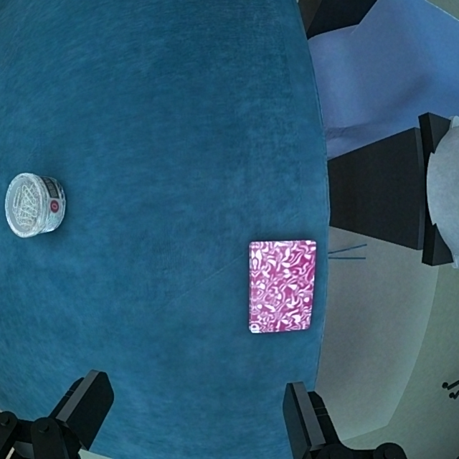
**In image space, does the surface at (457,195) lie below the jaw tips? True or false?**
False.

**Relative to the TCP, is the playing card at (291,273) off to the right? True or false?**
True.

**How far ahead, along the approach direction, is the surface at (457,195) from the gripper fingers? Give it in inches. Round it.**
3 in.

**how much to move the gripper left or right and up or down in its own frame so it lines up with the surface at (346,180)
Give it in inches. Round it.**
Right 9 in / up 5 in.

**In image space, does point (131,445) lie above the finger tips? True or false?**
False.

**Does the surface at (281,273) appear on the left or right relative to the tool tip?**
Right.

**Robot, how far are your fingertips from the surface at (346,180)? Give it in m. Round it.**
0.40 m.

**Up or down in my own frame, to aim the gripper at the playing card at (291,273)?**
Up.

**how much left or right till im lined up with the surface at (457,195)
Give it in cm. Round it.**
Right 23 cm.

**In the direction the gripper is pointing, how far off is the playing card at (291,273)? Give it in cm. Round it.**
11 cm.

